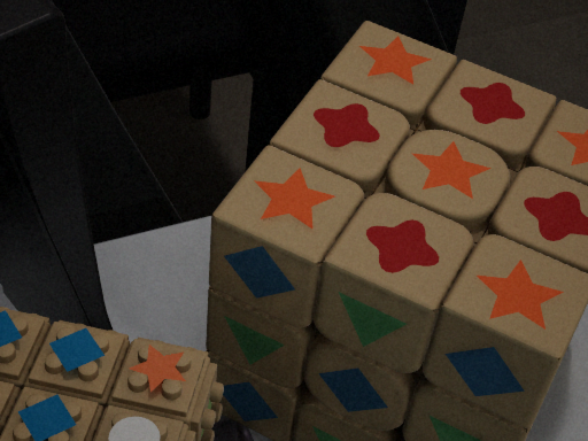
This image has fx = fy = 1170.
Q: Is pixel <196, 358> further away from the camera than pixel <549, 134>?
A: nope
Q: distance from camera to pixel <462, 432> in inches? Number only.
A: 11.7
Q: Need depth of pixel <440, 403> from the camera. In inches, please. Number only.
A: 11.6
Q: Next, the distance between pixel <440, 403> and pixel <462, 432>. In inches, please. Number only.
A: 0.4
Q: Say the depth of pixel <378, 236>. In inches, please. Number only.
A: 11.2
